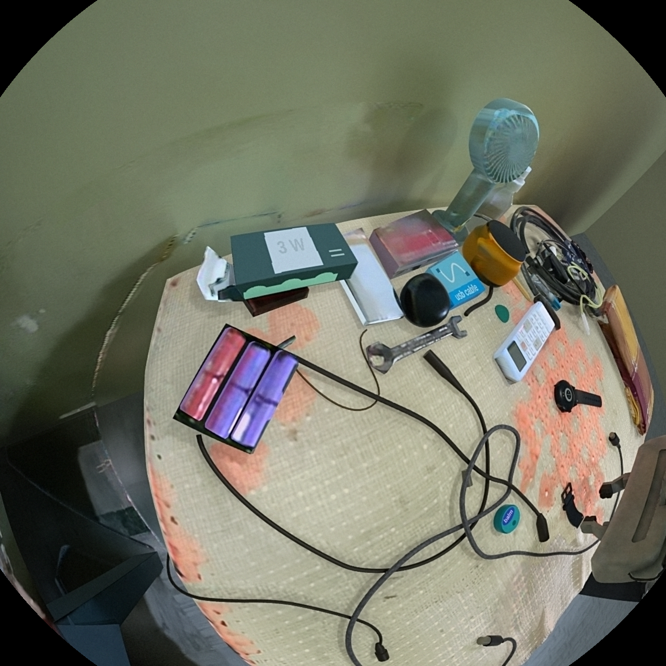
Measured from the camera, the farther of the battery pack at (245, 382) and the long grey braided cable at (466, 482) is the long grey braided cable.
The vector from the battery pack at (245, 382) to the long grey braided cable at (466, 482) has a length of 21 centimeters.
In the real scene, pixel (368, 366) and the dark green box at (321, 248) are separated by 11 centimeters, point to point.
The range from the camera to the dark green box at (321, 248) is 24 centimeters.
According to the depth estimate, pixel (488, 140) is 20 centimeters from the camera.
